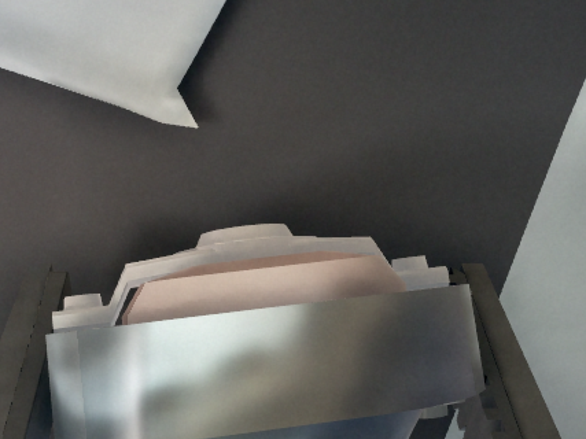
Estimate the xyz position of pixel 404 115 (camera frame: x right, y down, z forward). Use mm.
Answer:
(21, -19, 155)

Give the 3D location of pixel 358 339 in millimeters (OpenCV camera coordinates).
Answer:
(8, 14, 99)

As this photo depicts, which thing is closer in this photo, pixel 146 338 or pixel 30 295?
pixel 146 338

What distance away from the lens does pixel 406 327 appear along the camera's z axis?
101 millimetres

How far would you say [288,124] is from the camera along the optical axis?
0.154m

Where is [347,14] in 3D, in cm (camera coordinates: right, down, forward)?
(1.0, -3.8, 15.4)

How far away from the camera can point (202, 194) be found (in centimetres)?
15.3

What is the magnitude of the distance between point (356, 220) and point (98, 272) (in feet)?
0.163

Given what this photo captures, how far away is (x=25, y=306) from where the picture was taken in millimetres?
125

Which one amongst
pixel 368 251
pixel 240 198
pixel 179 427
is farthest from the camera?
pixel 240 198

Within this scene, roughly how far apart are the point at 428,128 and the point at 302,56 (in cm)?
2.7

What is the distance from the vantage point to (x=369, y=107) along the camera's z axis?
155 millimetres

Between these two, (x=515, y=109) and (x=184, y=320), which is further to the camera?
(x=515, y=109)

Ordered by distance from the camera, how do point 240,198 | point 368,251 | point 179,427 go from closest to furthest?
1. point 179,427
2. point 368,251
3. point 240,198

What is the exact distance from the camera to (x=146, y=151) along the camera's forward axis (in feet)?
0.500

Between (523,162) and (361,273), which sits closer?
(361,273)

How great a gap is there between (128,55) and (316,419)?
0.256ft

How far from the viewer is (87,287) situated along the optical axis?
0.152 m

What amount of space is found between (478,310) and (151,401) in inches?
2.23

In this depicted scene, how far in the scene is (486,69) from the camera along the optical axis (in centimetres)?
15.6

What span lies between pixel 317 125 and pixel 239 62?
0.062 ft

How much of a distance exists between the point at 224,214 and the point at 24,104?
0.141 feet

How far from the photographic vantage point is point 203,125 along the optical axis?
0.153 metres
